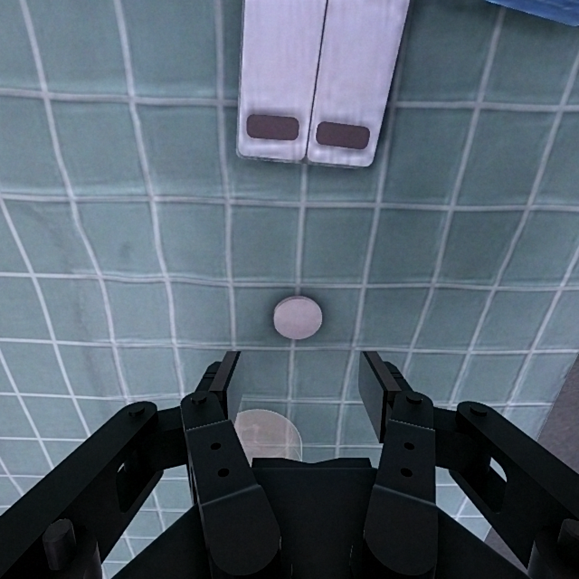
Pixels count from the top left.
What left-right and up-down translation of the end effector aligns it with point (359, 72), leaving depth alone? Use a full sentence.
The lateral and vertical move bringing the gripper in line with point (359, 72) is 2.2cm to the right and 12.7cm up.
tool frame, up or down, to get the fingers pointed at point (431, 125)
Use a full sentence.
For pointing at point (431, 125), the required vertical shift in the gripper's frame is up.
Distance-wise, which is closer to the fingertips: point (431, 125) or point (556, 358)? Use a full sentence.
Measured against point (431, 125) and point (556, 358), the gripper tips sit closer to point (431, 125).
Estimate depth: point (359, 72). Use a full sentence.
From where the picture was taken, point (359, 72) is about 12.8cm away.
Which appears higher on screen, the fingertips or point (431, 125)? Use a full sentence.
In the photo, point (431, 125) appears higher than the fingertips.
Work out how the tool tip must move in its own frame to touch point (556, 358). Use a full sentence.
In the gripper's frame, the offset from the fingertips to point (556, 358) is 17.2cm to the right, 2.2cm down and 6.0cm forward.
